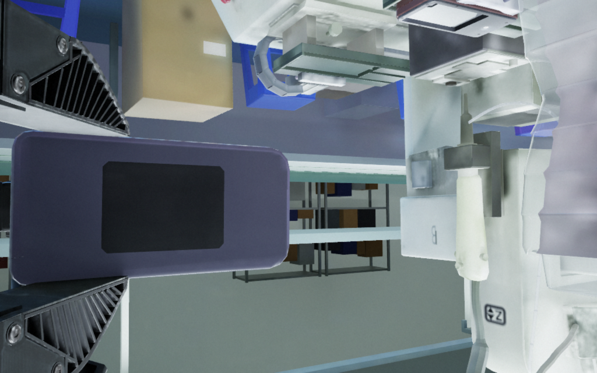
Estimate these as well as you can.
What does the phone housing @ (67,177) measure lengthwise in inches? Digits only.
4.2
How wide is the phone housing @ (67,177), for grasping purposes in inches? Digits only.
2.1
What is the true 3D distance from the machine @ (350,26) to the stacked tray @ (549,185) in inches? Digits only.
19.7
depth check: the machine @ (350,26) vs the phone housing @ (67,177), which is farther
machine
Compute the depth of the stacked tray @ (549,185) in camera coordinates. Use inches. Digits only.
8.6
